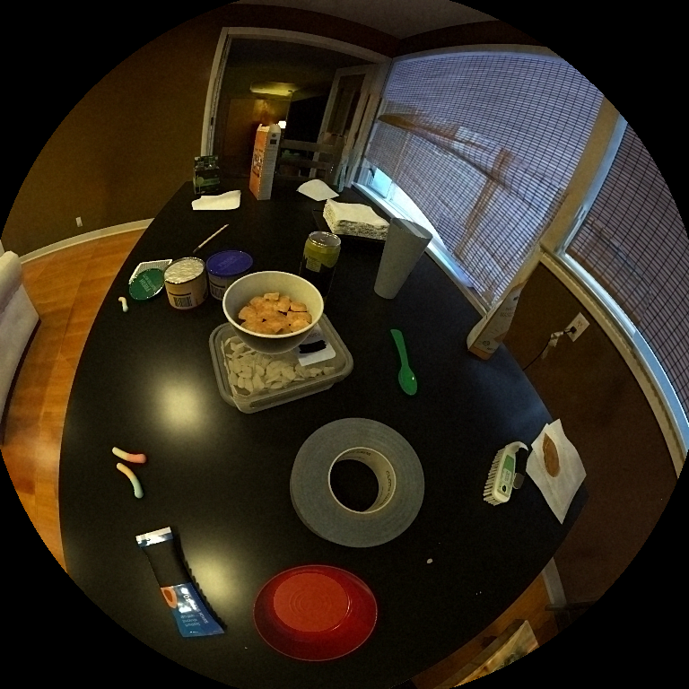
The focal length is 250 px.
(1) For this image, determine the depth of the tall cup at (401, 236). Say it as you would aloud.
Solution: four hundred thirty-five millimetres
(2) For this image, determine the depth of the napkin at (231, 202). Say it as you would aloud.
Solution: seven hundred sixty millimetres
(3) For this image, determine the depth of the grey tape roll at (313, 489). Say it as you would aloud.
Solution: two hundred twenty-three millimetres
(4) For this image, determine the depth of the green round lid at (140, 286). Say it as you would aloud.
Solution: three hundred eighty-two millimetres
(5) For this image, determine the depth of the red plastic bowl at (339, 623). Say it as you would aloud.
Solution: one hundred forty-nine millimetres
(6) For this image, determine the depth of point (218, 478). Say it as you would aloud.
Solution: two hundred forty-one millimetres
(7) What distance is point (213, 212) from the camera at? Say it as you would aloud.
Solution: six hundred ninety-six millimetres
